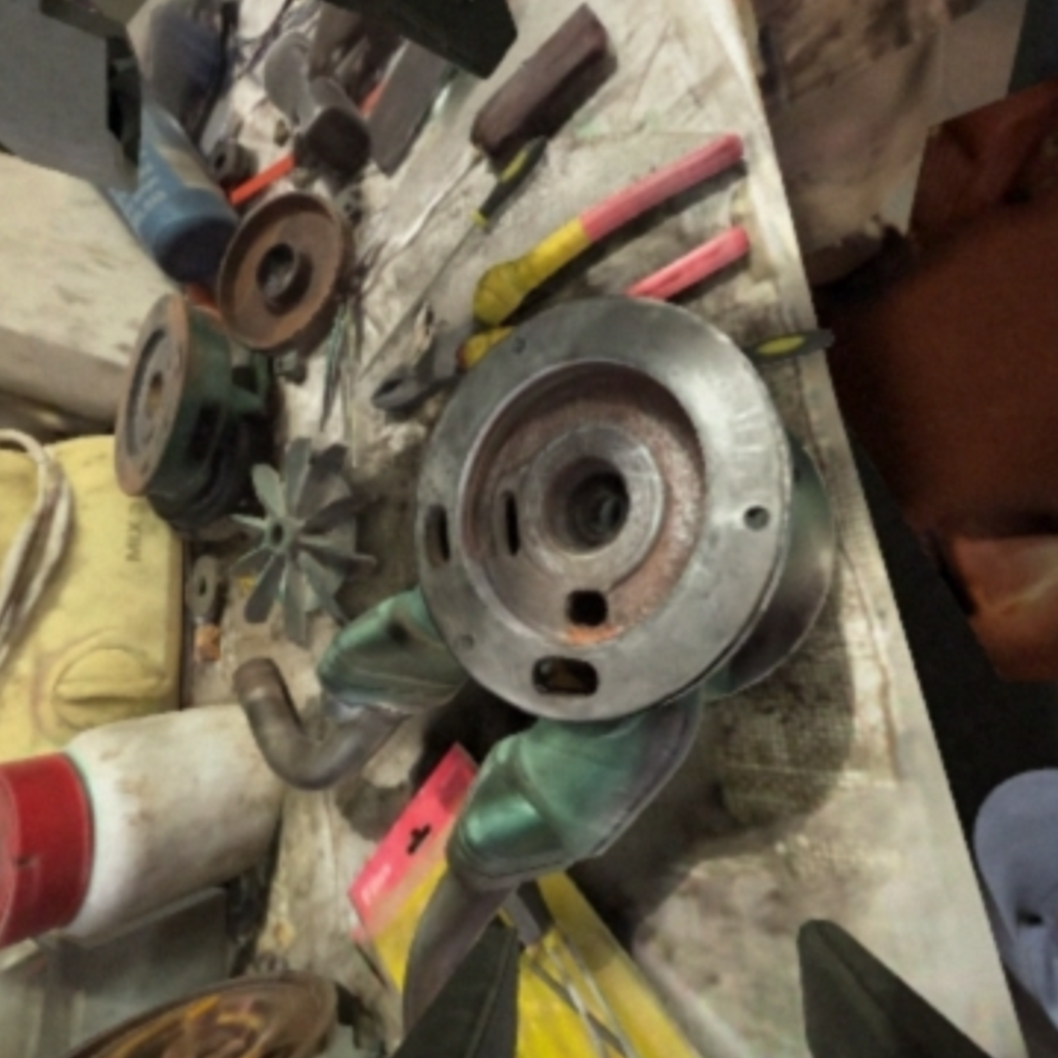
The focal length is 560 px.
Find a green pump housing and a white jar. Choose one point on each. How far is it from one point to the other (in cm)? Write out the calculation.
Green pump housing: pixel (621, 603), depth ~ 15.6 cm
White jar: pixel (171, 815), depth ~ 26.0 cm
Gap across the image ~ 23.3 cm
Depth gap = 26.0 - 15.6 = 10.4 cm
Total distance = sqrt(gap across the image**2 + depth gap**2) = sqrt(23.3**2 + 10.4**2) = 25.5 cm
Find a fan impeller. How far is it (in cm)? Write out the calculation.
Position in the image: (321, 533)
Edges: (261, 622), (348, 447)
Size in the image = sqrt((348 - 261)**2 + (622 - 447)**2) = 195 px
Real size ~ 11.3 cm
Depth = focal length * real size / size in the image = 560 * 11.3 / 195 = 32.5 cm
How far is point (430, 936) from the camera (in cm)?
19.1
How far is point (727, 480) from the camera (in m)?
0.135
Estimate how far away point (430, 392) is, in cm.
28.9
